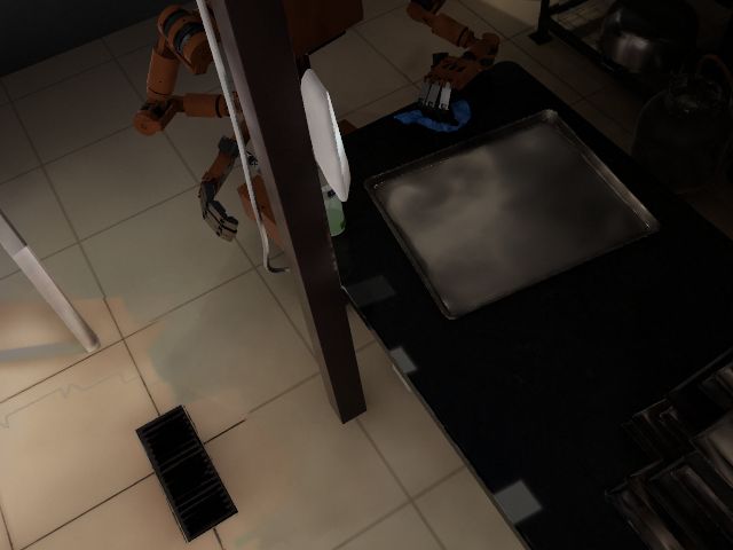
**Question:** Tell me how far it is between the silver steel tray at pixel column 551, row 214 and the spot at pixel column 535, row 80. Use meters.
**Answer:** 0.60 m

**Question:** Tell me the distance from the viewpoint to the silver steel tray at pixel column 551, row 214. Use meters.
**Answer:** 2.08 m

**Question:** From where this photo was taken, how far away is the black floor drain grate at pixel column 231, row 509 in meters?
**Answer:** 2.47 m

**Question:** What's the camera's distance to the spot at pixel column 535, row 80 in meters?
**Answer:** 2.44 m

**Question:** Would you say the large dark rounded container at pixel column 690, row 139 is behind the spot at pixel column 671, row 321, depth-wise, from the camera's view? Reply YES or NO.
**Answer:** YES

**Question:** how far away is the spot at pixel column 204, row 511 from the camera in this shot
Use meters.
**Answer:** 2.48 m

